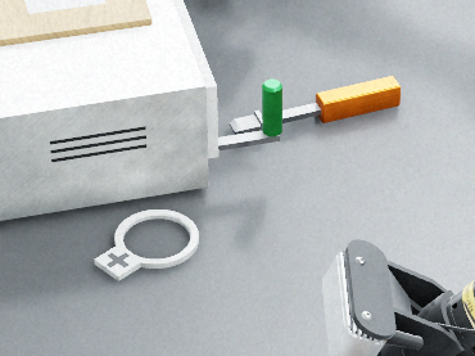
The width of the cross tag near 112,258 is 0.2 feet.
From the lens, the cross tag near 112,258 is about 4.7 feet away.
